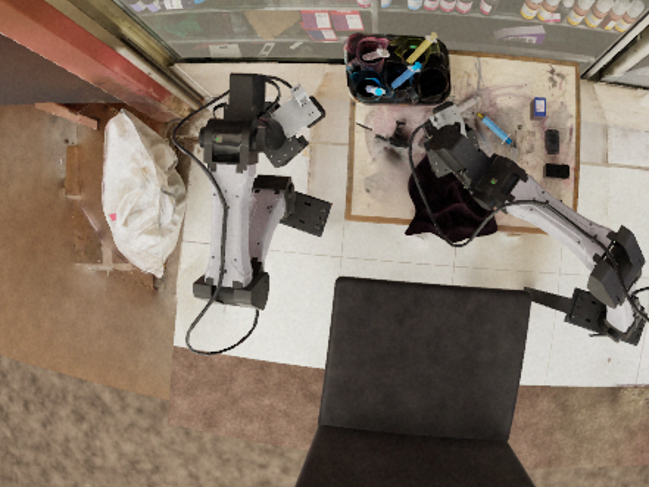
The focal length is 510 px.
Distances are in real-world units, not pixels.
I'm wondering how far the spot at pixel (31,187) is from the spot at pixel (68,256). Answer: 0.37 meters
The spot at pixel (68,256) is how far from the camera? Answer: 1.91 meters
Can you tell if the white sack near (149,199) is more than 0.92 meters away from the camera? Answer: Yes
State how much farther from the camera the spot at pixel (91,309) is than the spot at pixel (424,58). Answer: 0.82 meters
Estimate, in the real 3D scene, the distance from the spot at pixel (499,265) to the white sack near (149,199). Answer: 1.22 meters
